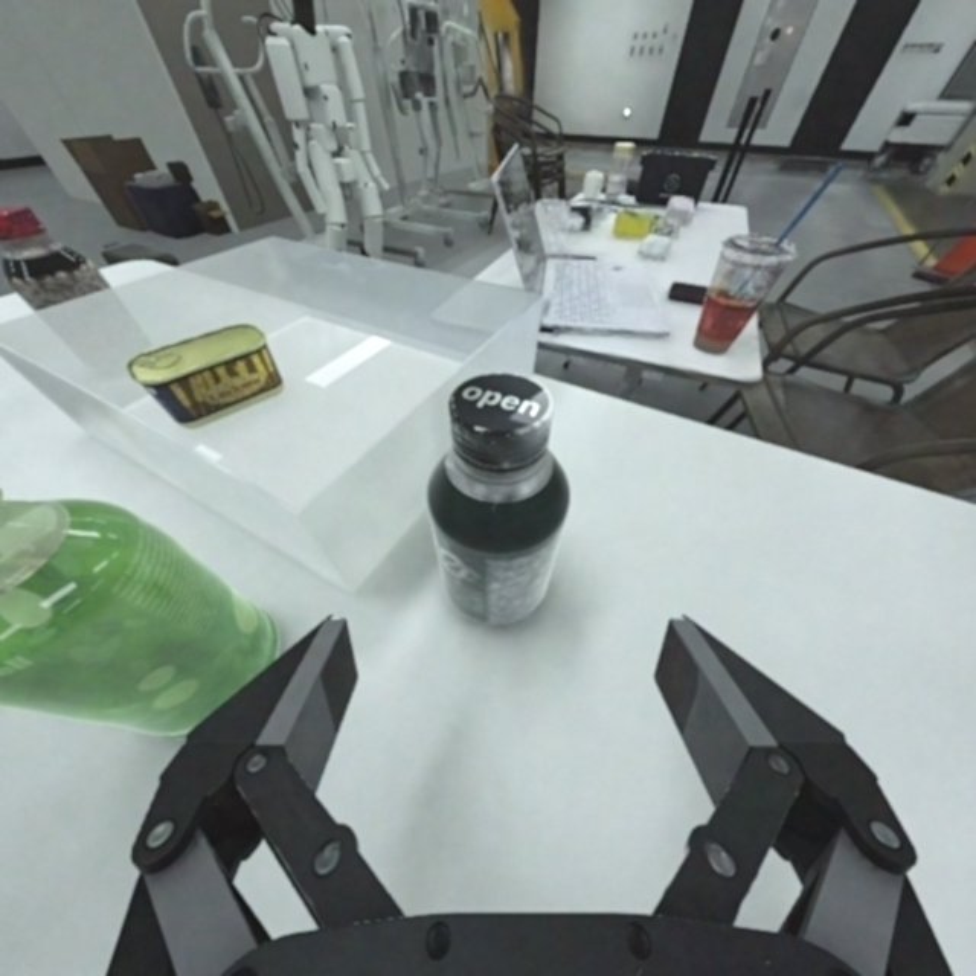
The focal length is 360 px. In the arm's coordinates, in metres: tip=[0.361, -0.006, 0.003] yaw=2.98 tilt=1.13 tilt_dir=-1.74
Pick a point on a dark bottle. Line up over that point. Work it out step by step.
Dark bottle: at (511, 563)
Spot straight below the gripper: (499, 662)
Gap right in the picture ≈ 0.004 m
Gap up in the picture ≈ 0.019 m
Picture right, in the arm's axes = (cos(yaw), sin(yaw)) = (cos(2.98), sin(2.98)) = (-0.987, 0.161)
Picture up, in the arm's axes = (-sin(yaw), cos(yaw)) = (-0.161, -0.987)
Move = gap right × picture right + gap up × picture up = 0.004 × (-0.987, 0.161) + 0.019 × (-0.161, -0.987) = (-0.007, -0.018) m
Target = tip + move = (0.361, -0.006) + (-0.007, -0.018) = (0.354, -0.024) m
Length of the move = √((-0.007)² + (-0.018)²) = 0.019 m
Lined up to begin with (within 0.02 m)? 0.019 < 0.02, so yes
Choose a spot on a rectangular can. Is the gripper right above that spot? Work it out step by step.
Rectangular can: at (170, 372)
Spot straight below the gripper: (499, 662)
Gap right in the picture ≈ -0.262 m
Gap up in the picture ≈ 0.204 m
Picture right, in the arm's axes = (cos(yaw), sin(yaw)) = (cos(2.98), sin(2.98)) = (-0.987, 0.161)
Picture up, in the arm's axes = (-sin(yaw), cos(yaw)) = (-0.161, -0.987)
Move = gap right × picture right + gap up × picture up = -0.262 × (-0.987, 0.161) + 0.204 × (-0.161, -0.987) = (0.226, -0.244) m
Target = tip + move = (0.361, -0.006) + (0.226, -0.244) = (0.587, -0.250) m
Length of the move = √(0.226² + (-0.244)²) = 0.333 m
Lined up (within 0.02 m)? 0.333 ≥ 0.02, so no
